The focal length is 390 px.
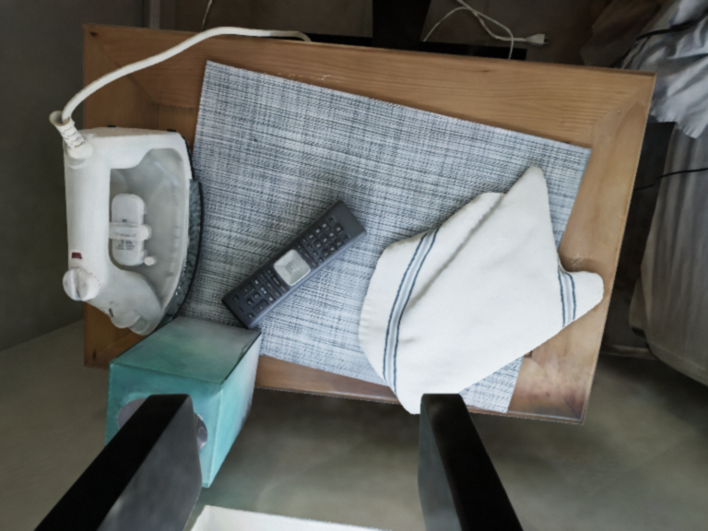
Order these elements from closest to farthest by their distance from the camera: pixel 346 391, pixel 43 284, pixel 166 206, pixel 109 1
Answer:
pixel 166 206, pixel 346 391, pixel 43 284, pixel 109 1

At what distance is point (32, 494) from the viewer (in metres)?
0.391

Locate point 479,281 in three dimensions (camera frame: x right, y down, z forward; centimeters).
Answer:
(14.8, 1.9, 45.5)

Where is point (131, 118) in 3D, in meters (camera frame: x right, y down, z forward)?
(-0.262, -0.173, 0.454)

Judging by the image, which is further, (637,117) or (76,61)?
(76,61)

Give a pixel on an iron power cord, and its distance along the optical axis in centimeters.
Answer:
(108, 77), 30.2 centimeters

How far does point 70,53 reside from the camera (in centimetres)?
76.0

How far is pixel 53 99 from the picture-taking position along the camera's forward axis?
73.4 cm

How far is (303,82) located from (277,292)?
9.53 inches

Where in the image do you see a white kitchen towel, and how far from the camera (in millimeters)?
(506, 274), 451 millimeters

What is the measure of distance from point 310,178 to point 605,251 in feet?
1.167

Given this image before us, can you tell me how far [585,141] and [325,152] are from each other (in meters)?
0.294

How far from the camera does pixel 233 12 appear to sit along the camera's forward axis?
1.004 m

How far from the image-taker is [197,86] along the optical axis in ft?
1.460

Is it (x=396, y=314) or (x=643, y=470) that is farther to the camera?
(x=643, y=470)

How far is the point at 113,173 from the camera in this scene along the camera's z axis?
403 millimetres

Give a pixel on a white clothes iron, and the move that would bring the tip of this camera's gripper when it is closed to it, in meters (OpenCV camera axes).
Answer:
(112, 224), offset (-0.246, -0.075, 0.333)

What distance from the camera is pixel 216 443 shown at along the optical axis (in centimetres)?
37.5

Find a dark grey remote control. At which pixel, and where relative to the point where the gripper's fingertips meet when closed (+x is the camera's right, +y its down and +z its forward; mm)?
[265,278], offset (-94, -16, 374)

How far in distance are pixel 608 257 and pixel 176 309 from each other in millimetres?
519

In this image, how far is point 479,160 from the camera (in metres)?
0.441
